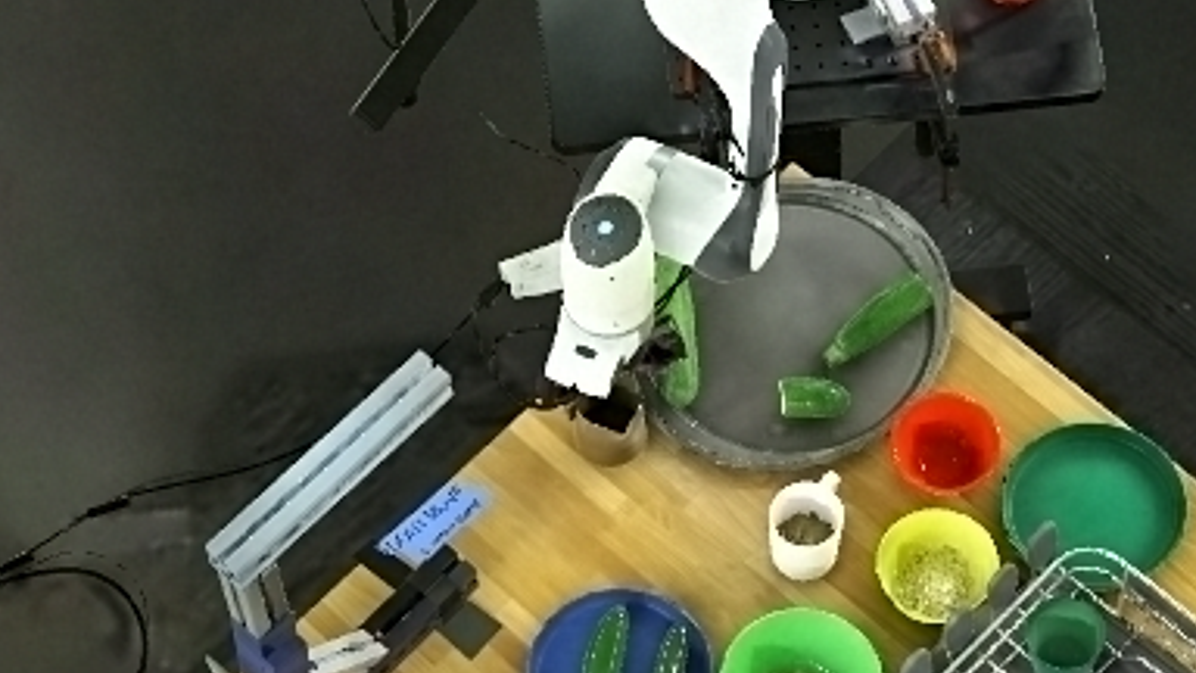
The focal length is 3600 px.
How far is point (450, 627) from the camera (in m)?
3.620
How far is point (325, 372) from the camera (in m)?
4.608
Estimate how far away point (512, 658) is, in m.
3.602
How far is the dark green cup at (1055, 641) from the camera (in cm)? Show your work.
True size ≈ 7.6 cm
Endpoints: (1028, 641), (1104, 641)
Size in pixels = 1104 - 1028 = 76 px
Distance = focal length · true size / size in pixels = 3600 · 7.6 / 76 = 360.0 cm
